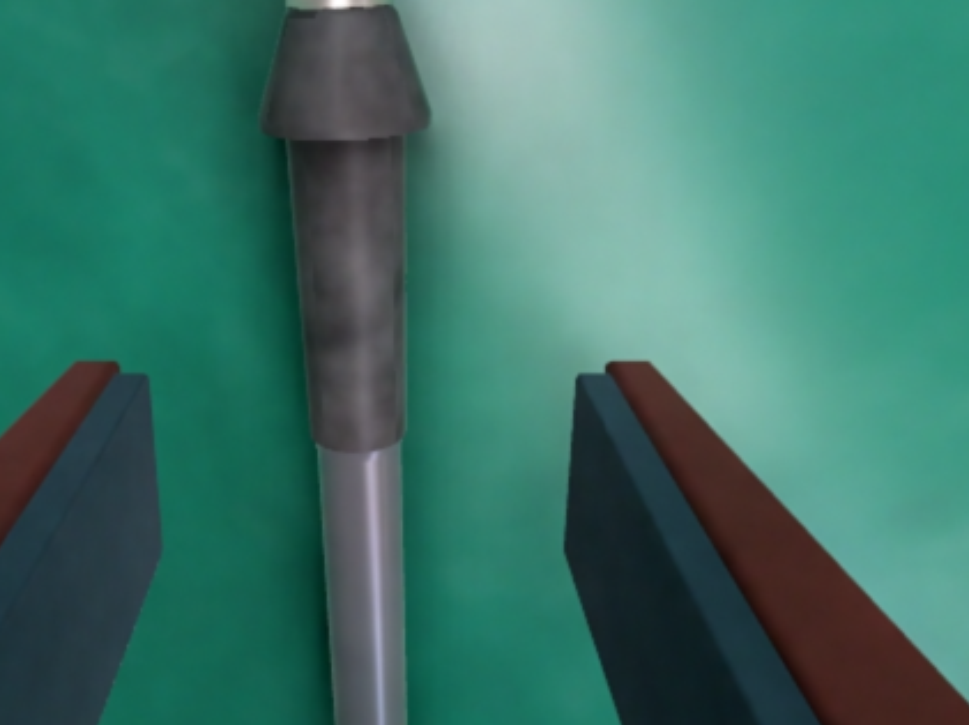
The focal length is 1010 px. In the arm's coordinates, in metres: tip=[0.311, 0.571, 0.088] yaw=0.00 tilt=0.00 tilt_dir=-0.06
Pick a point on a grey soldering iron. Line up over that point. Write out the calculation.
Grey soldering iron: pixel (314, 90)
Spot straight below the gripper: (365, 353)
Gap right in the image ≈ -0.006 m
Gap up in the image ≈ 0.032 m
Image right, in the arm's axes = (cos(yaw), sin(yaw)) = (cos(0.00), sin(0.00)) = (1.000, 0.000)
Image up, in the arm's axes = (-sin(yaw), cos(yaw)) = (0.000, 1.000)
Move = gap right * image right + gap up * image up = -0.006 * (1.000, 0.000) + 0.032 * (0.000, 1.000) = (-0.006, 0.032) m
New position = tip + move = (0.311, 0.571) + (-0.006, 0.032) = (0.305, 0.603) m
Distance to move = sqrt((-0.006)^2 + 0.032^2) = 0.033 m
Lined up already (within 0.02 m)? 0.033 >= 0.02, so no
